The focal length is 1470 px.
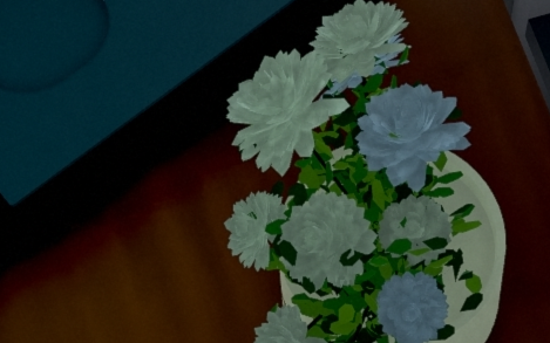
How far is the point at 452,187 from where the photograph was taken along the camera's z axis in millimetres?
692

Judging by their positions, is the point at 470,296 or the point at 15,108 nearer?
the point at 470,296

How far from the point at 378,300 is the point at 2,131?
0.747 ft

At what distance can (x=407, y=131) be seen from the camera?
615 mm

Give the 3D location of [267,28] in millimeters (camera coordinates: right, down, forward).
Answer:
(-4, -73, 753)

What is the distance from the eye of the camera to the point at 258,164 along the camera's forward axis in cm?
62.4

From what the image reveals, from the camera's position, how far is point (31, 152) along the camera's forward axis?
28.38 inches

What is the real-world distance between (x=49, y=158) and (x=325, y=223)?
174mm

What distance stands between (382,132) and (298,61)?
50mm

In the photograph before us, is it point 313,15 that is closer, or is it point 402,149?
point 402,149

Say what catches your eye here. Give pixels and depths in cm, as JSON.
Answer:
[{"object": "white pot", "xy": [420, 231], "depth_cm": 62.2}]

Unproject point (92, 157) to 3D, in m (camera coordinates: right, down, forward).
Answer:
(-0.090, -0.007, 0.728)

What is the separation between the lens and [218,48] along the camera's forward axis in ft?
2.421

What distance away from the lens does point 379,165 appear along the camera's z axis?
624 mm

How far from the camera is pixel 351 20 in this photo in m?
0.635

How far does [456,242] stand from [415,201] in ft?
0.191

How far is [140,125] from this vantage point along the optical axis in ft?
2.421

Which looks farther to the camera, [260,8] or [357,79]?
[260,8]
